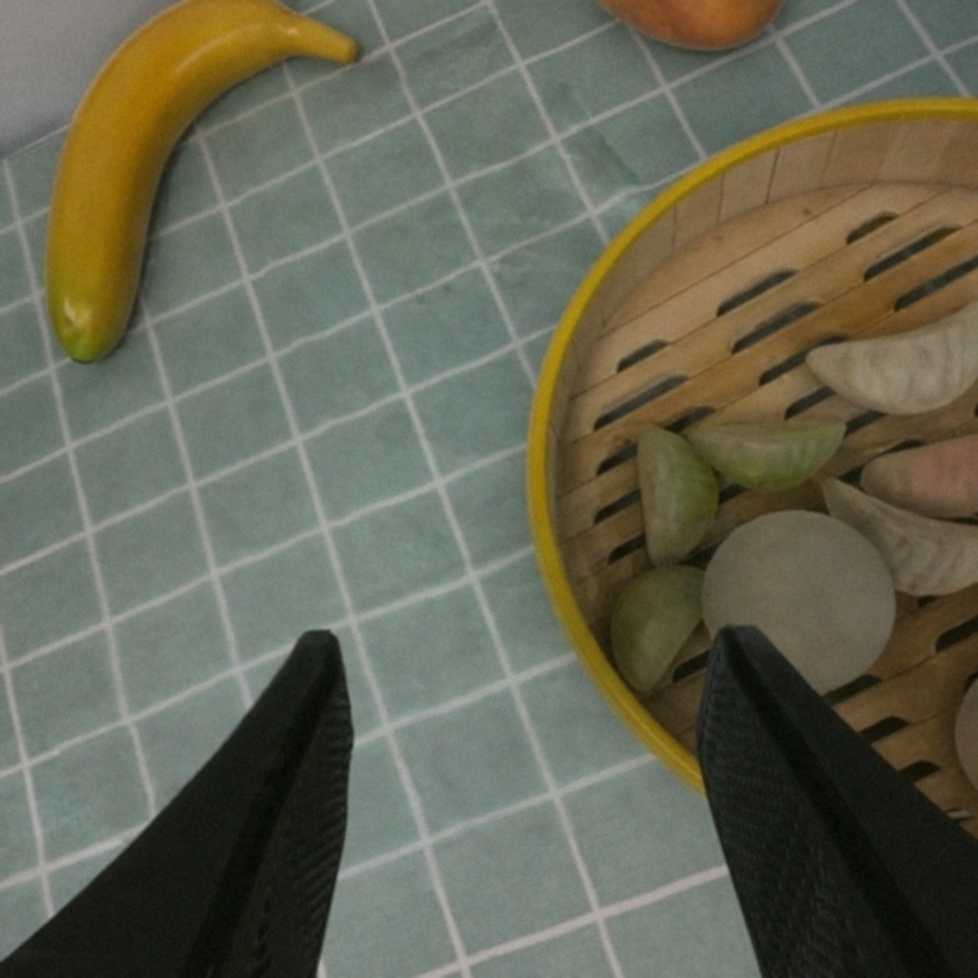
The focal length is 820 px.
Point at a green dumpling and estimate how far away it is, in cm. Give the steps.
Location: (765, 448)
Edges: (766, 424), (769, 491)
Size in the image = sqrt((769 - 766)**2 + (491 - 424)**2) = 67 px
True size ~ 2.0 cm
Distance = focal length * true size / size in the image = 820 * 2.0 / 67 = 24.5 cm
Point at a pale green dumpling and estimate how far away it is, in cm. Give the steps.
Location: (664, 629)
Edges: (619, 667), (688, 566)
Size in the image = sqrt((688 - 619)**2 + (667 - 566)**2) = 122 px
True size ~ 3.7 cm
Distance = focal length * true size / size in the image = 820 * 3.7 / 122 = 24.9 cm
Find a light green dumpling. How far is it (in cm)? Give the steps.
Location: (661, 452)
Edges: (672, 433), (686, 553)
Size in the image = sqrt((686 - 672)**2 + (553 - 433)**2) = 121 px
True size ~ 3.8 cm
Distance = focal length * true size / size in the image = 820 * 3.8 / 121 = 25.8 cm
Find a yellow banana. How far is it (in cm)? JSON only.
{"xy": [84, 311], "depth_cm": 32.6}
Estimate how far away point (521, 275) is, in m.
0.324
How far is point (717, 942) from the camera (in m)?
0.257
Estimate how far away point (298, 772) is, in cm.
8.3
